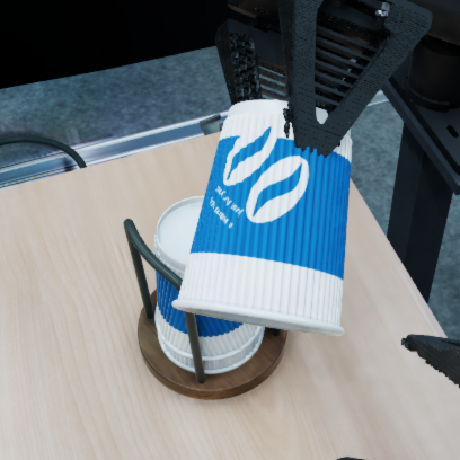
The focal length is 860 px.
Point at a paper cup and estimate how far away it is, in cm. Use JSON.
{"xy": [290, 257], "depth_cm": 34.6}
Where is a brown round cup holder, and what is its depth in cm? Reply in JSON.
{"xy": [188, 385], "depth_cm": 57.9}
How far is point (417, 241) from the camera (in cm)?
89.5
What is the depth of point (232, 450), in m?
0.561
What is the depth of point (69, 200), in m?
0.714
